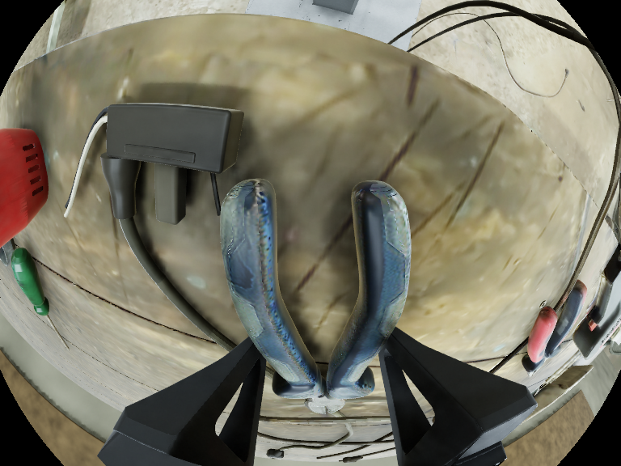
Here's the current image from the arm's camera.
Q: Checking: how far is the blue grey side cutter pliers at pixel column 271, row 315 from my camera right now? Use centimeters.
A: approximately 7.7 cm
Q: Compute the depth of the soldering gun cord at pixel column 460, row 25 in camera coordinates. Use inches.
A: approximately 6.7 in
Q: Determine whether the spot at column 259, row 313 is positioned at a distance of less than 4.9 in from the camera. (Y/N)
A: Y
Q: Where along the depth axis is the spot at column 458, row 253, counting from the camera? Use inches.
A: approximately 3.4 in
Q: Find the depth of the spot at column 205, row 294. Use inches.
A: approximately 3.8 in
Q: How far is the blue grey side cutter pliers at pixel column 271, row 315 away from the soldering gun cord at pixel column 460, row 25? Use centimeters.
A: approximately 37.1 cm
